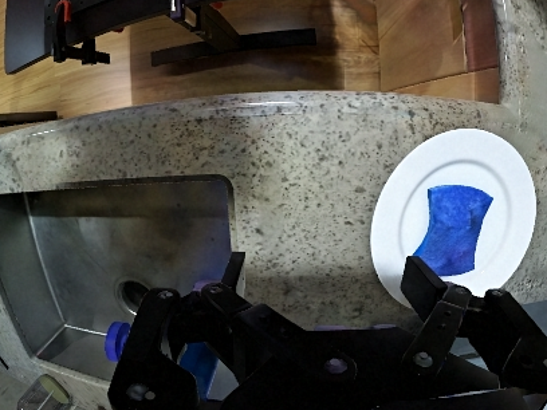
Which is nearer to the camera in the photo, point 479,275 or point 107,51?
point 479,275

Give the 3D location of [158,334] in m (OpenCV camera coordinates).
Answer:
(-0.035, 0.039, 0.084)

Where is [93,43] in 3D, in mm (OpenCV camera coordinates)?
(-314, -284, 425)

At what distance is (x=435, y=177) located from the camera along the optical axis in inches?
11.81

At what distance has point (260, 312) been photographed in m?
0.093

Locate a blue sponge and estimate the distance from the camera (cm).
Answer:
[455, 220], 29.1 cm

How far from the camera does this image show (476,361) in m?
0.316

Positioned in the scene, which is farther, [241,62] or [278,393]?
[241,62]

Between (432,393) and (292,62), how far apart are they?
3.840 ft

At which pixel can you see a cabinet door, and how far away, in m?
(422, 8), 0.522 m

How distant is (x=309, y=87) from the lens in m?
1.099

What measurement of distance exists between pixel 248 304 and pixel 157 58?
1.167 m

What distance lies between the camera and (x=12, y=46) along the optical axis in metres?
0.380

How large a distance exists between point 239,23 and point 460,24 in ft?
2.915

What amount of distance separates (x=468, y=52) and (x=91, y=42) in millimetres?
632

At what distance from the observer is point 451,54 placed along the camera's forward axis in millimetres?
446

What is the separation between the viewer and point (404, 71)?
27.96 inches

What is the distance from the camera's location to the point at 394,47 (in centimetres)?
75.7

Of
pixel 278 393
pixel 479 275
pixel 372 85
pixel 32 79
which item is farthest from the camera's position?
pixel 32 79
